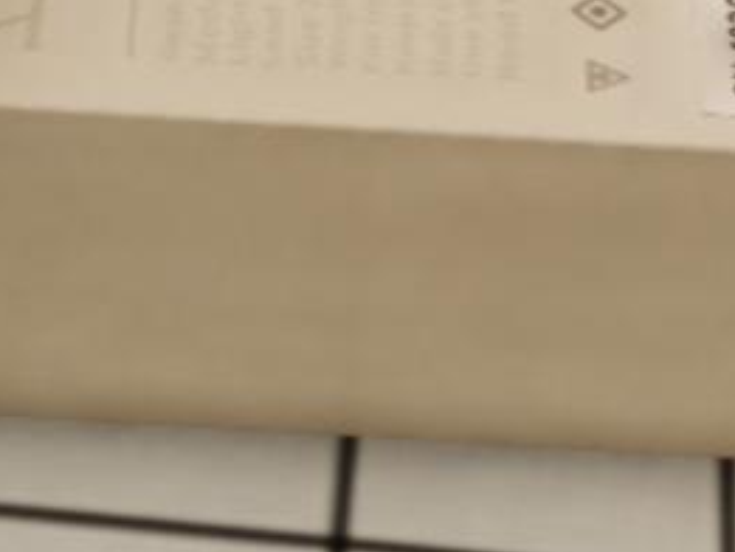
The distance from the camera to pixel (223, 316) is 42.6 centimetres.
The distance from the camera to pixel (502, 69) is 41.2 centimetres.
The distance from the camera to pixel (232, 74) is 40.8 centimetres.
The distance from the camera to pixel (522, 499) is 43.6 centimetres.
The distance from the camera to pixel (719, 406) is 43.6 centimetres.
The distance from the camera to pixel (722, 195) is 41.0 centimetres.
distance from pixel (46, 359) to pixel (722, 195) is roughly 8.6 centimetres
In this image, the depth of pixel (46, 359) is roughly 43.1 centimetres.
